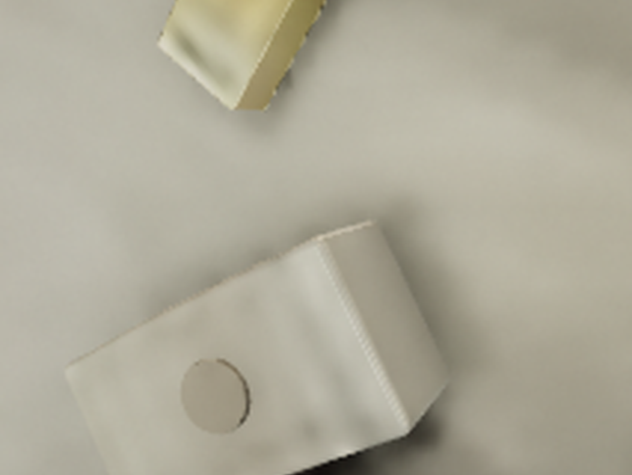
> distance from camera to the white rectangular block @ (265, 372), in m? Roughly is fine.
Depth: 0.11 meters.
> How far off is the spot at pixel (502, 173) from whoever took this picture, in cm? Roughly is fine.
Its depth is about 10 centimeters.
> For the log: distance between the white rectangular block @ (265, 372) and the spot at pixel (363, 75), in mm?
Estimated: 61 millimeters.
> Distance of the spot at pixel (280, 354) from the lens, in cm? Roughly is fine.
That's 11 centimeters.
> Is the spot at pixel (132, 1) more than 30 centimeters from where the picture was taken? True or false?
false
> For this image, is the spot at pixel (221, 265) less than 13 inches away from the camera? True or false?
true
